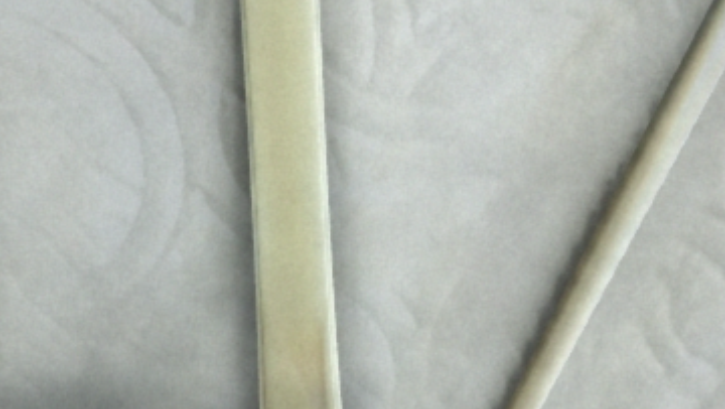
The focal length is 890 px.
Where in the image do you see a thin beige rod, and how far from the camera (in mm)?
(647, 180), 132 mm

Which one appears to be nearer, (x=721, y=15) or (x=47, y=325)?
(x=721, y=15)

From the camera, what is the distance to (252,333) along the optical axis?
0.481 ft

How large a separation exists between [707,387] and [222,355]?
3.32 inches

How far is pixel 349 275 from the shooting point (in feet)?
0.466

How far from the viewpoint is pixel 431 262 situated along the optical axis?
0.142 meters

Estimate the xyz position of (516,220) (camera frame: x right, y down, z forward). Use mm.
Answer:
(24, 2, 139)

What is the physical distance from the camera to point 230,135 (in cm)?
13.0

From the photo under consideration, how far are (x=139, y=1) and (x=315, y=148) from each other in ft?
0.102

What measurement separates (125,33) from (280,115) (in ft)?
0.080

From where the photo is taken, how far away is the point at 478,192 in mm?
136

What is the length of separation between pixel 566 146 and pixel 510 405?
4.8cm

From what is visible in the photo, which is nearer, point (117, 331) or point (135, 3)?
point (135, 3)

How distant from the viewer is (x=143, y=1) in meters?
0.119

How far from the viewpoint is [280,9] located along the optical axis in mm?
117

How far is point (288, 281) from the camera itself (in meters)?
0.133

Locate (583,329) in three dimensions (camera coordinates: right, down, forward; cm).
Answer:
(3.6, 2.0, 14.6)
